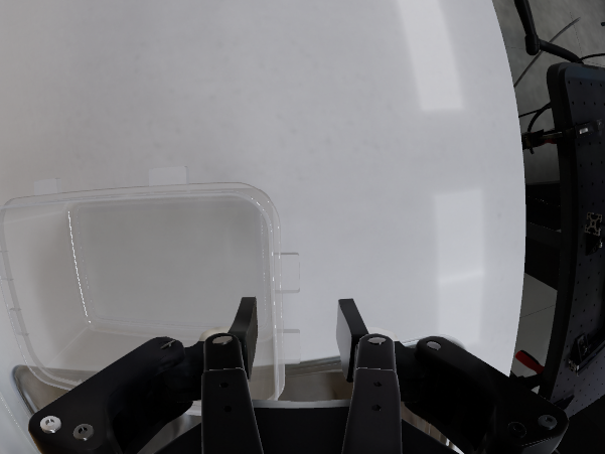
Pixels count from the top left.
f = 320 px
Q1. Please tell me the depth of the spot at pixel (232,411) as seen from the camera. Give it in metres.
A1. Approximately 0.062 metres.

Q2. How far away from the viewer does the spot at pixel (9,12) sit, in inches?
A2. I'd say 6.5 inches.

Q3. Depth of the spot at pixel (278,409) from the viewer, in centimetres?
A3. Roughly 6.9 centimetres from the viewpoint.

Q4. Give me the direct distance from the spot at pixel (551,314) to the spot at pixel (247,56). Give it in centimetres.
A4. roughly 171.0 centimetres

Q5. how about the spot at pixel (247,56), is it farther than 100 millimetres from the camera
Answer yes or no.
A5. yes

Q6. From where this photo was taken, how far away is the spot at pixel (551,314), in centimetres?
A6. It's roughly 120.8 centimetres from the lens.

